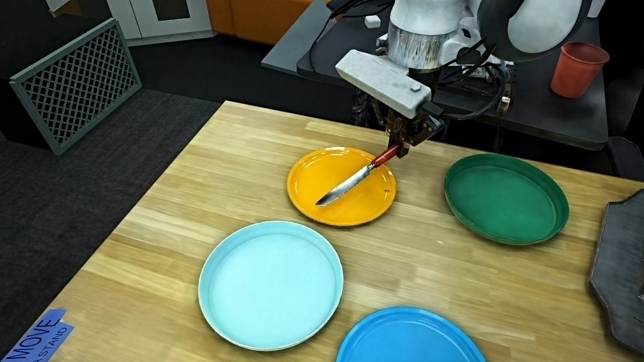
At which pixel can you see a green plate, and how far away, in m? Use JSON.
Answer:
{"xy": [512, 189], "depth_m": 0.648}

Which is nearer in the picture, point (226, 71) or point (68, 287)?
point (68, 287)

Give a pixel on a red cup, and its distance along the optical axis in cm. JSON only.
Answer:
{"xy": [569, 82], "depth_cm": 73.1}

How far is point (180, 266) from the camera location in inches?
21.46

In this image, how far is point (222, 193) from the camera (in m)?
0.641

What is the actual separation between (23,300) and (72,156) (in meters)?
0.720

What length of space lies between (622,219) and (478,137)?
880mm

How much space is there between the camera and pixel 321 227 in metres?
0.594

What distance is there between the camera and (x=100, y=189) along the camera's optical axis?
1.631 metres

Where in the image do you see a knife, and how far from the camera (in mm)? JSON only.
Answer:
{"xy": [346, 185], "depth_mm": 615}

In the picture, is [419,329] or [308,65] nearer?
[419,329]

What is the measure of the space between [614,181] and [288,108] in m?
1.575

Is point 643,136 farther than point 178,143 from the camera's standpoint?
No

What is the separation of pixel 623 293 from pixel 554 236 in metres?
0.111

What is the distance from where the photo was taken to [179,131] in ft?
6.253

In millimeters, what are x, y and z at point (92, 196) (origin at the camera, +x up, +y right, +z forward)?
(-63, -935, 1604)

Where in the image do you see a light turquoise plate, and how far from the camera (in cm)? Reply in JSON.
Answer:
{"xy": [256, 305], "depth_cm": 50.2}

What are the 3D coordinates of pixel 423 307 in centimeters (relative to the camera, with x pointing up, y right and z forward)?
(-16.2, 13.0, 50.4)

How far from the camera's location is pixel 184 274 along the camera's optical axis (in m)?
0.536

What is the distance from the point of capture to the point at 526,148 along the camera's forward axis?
183.0cm

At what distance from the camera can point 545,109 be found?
0.728 m
